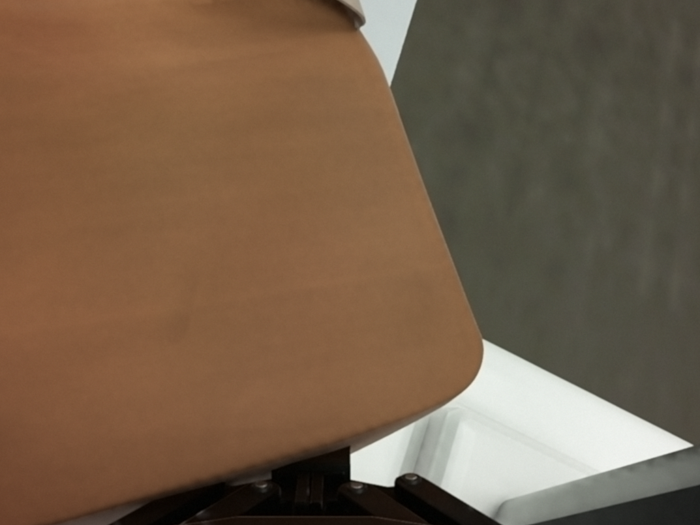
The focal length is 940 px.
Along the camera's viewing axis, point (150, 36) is 18.7 centimetres out.
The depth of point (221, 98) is 18.5 centimetres.
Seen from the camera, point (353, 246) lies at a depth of 18.5 centimetres.
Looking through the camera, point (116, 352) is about 16.2 centimetres away.
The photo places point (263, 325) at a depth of 17.3 centimetres.
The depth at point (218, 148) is 18.0 centimetres.
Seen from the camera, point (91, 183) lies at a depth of 16.9 centimetres.
